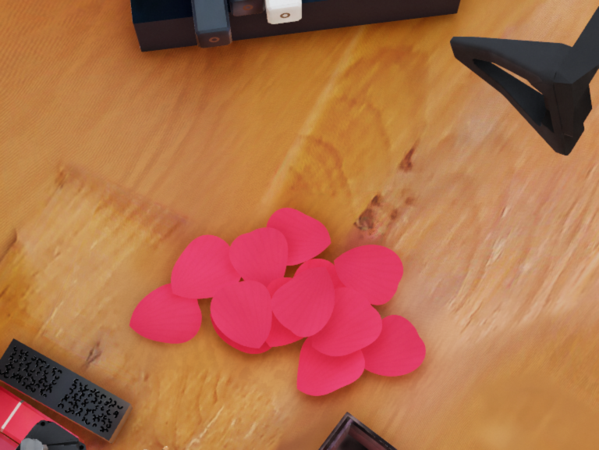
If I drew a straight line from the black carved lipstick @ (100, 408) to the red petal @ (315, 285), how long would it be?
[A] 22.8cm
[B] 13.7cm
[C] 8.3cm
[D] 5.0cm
[B] 13.7cm
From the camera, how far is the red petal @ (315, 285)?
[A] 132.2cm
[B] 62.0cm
[B] 62.0cm
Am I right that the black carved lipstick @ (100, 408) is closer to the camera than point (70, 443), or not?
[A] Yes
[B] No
[B] No
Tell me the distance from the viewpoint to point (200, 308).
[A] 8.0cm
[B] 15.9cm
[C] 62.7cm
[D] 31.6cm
[C] 62.7cm
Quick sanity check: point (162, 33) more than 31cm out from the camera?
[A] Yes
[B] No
[A] Yes
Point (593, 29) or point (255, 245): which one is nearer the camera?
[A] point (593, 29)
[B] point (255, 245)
[A] point (593, 29)
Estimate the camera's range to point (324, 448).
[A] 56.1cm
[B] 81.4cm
[A] 56.1cm
